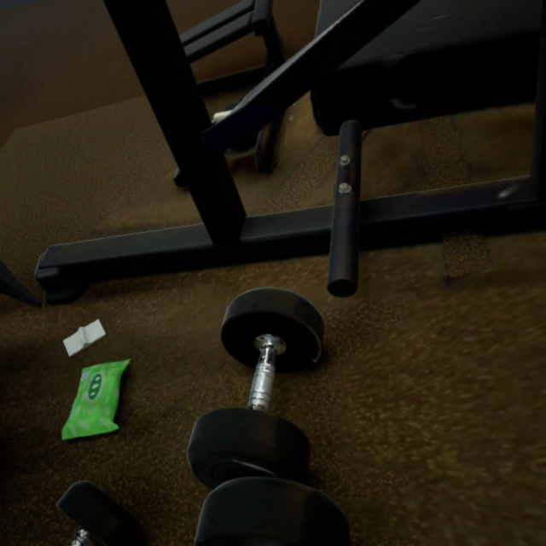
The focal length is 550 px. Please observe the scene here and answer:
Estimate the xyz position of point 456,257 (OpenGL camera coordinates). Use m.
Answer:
(0.312, 0.027, -0.928)

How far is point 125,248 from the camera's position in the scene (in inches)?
43.12

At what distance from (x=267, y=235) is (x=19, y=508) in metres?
0.589

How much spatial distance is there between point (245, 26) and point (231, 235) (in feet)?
2.264

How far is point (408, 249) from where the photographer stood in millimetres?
972

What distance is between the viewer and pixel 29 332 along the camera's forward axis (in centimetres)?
110.0

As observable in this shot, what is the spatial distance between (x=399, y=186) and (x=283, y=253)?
27.7 centimetres

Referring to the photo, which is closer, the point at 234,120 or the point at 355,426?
the point at 355,426

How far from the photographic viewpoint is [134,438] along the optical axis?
0.847 m

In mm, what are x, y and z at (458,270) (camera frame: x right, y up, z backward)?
(308, 5, -907)

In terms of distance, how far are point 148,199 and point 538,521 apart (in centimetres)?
104.6

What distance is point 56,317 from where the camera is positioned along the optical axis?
1.109m

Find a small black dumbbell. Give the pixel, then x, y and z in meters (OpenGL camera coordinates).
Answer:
(85, 496), at (-0.231, -0.276, -0.673)

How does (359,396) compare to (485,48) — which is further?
(485,48)

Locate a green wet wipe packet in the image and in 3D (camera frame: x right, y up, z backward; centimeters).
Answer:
[96, 403], at (-28.2, -20.8, -87.6)

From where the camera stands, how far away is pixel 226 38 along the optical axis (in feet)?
4.673

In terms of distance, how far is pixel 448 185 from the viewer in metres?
1.065

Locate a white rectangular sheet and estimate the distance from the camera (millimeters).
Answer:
[97,331], 1039 millimeters

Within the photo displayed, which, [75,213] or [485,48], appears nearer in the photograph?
[485,48]

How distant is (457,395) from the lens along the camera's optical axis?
749mm
